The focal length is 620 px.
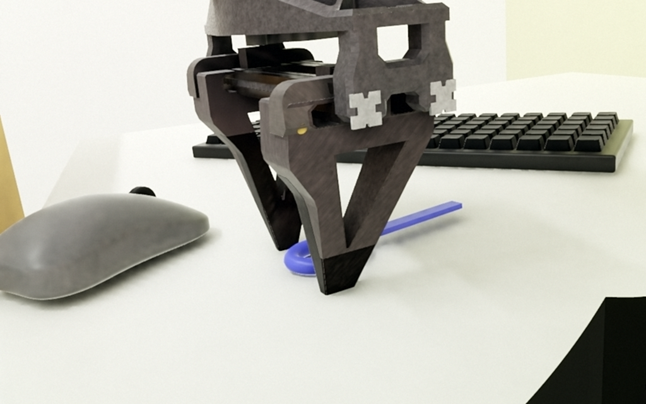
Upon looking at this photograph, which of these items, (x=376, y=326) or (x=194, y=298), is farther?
(x=194, y=298)

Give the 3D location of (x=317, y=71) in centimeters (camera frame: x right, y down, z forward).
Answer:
(-0.2, -5.0, 23.6)

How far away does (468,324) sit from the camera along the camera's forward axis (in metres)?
0.229

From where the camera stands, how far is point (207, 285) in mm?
288

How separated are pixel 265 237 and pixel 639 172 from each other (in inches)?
9.58

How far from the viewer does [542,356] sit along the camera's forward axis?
204 millimetres

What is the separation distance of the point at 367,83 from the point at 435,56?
0.029 m

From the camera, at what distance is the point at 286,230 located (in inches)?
12.63

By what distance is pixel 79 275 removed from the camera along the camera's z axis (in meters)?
0.279

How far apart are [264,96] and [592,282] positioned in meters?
0.158

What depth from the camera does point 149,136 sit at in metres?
0.739

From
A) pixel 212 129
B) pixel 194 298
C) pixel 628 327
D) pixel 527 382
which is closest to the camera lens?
pixel 628 327

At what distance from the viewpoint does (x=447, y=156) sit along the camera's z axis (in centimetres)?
45.1

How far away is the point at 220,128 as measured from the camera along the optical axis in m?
0.298

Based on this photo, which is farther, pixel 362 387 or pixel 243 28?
pixel 243 28

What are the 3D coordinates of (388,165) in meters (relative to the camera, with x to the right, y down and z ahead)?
(0.026, -0.015, 0.246)

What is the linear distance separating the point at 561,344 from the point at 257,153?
16.7 centimetres
